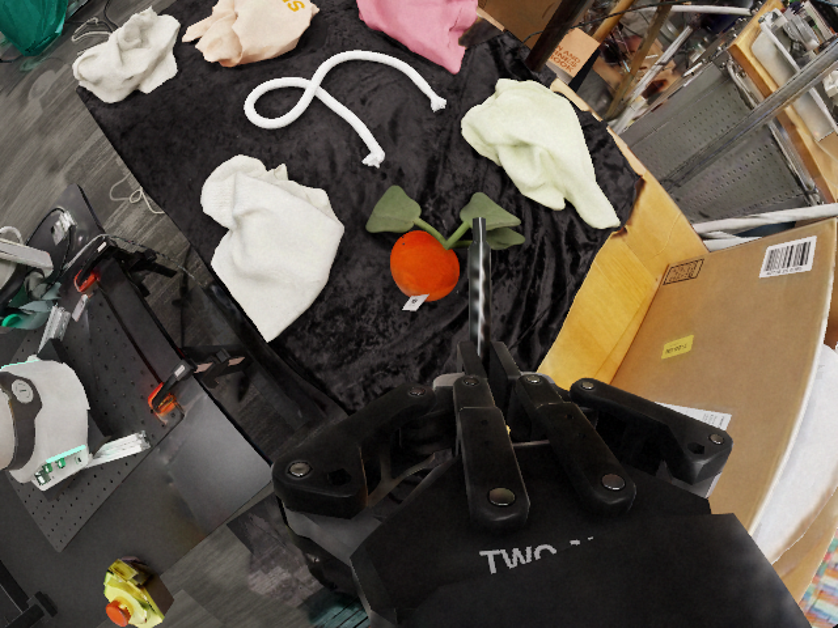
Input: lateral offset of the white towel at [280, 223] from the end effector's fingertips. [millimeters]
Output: 174 mm to the left
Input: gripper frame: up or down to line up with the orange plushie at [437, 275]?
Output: down
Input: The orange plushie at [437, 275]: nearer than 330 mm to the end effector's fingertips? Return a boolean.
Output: true
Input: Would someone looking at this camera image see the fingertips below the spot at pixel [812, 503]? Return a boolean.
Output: false
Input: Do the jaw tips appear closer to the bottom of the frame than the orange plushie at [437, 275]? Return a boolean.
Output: true
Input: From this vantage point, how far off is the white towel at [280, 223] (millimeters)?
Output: around 395 mm
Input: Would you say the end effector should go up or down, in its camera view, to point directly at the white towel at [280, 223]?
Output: up
